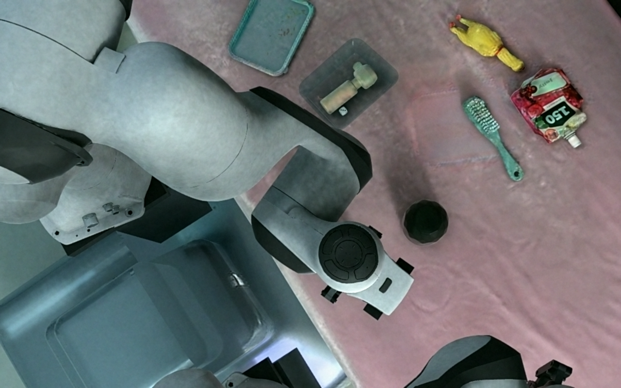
distance from camera to the teal plastic box lid at 262,37?
1197 millimetres.
How far would I have to move to get from the green brush at 487,129 to the yellow rubber chicken at 476,33 in a straight line?
167 millimetres.
what is distance of the yellow rubber chicken at 476,33 to the camera
1136 millimetres.
Roughly how far is the black dice shaker at 420,218 from the red jelly drink pouch at 556,107 in the actual scene?
303 millimetres.
In this picture, how far from the camera is the red jelly drink pouch at 556,107?
1107 millimetres.
In this picture, how far from the camera is the black dice shaker at 420,218?
1060 millimetres.
Estimate how far the teal plastic box lid at 262,37 lies from pixel 331,51 in the physical scene.
128 millimetres.
